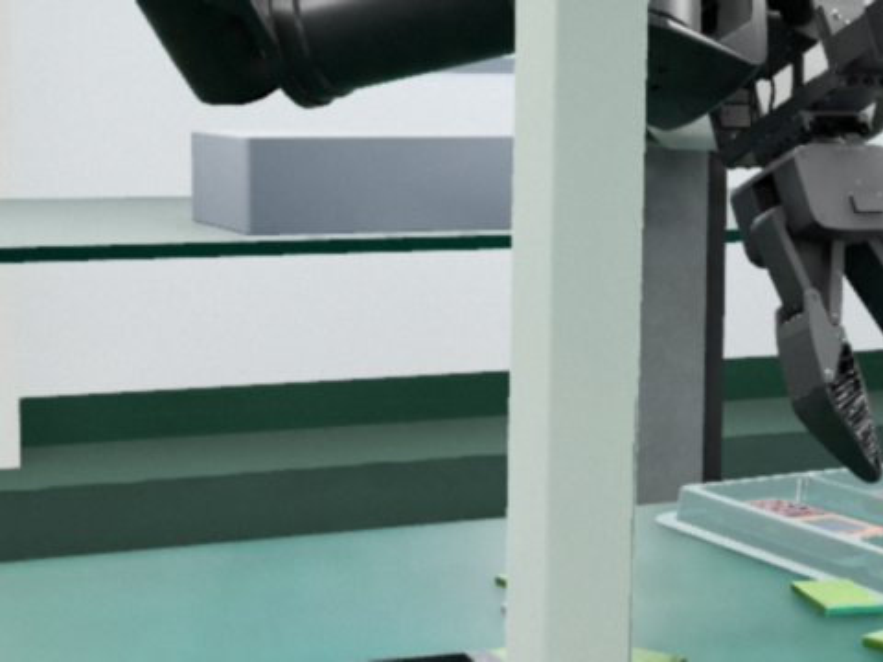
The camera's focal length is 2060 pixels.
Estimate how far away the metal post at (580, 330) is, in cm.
89.6
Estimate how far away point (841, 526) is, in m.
1.245
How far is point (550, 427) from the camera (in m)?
0.849
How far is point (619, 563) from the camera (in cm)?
87.0
